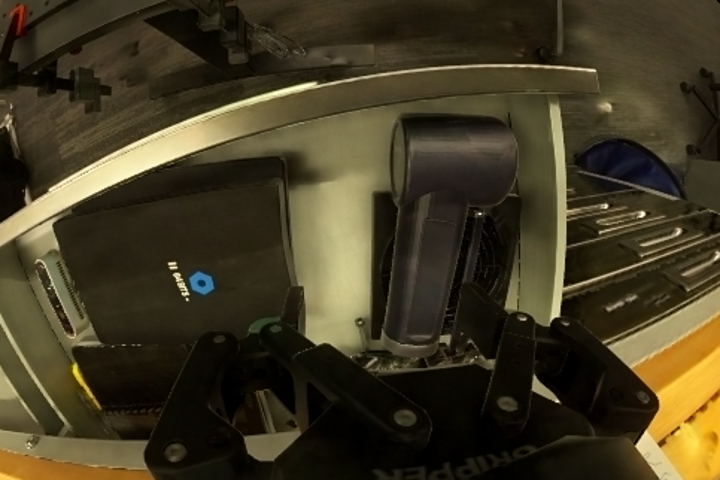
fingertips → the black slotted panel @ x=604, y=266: 34 cm
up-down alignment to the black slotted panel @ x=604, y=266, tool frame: down: 3 cm
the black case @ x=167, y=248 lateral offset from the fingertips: left: 14 cm
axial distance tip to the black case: 6 cm
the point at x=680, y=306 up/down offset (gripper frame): down: 3 cm
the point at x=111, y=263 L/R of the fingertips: left
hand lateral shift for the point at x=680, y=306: right: 35 cm
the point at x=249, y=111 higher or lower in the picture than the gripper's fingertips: higher
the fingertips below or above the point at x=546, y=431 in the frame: above
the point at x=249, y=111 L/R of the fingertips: left
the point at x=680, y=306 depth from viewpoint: 21 cm
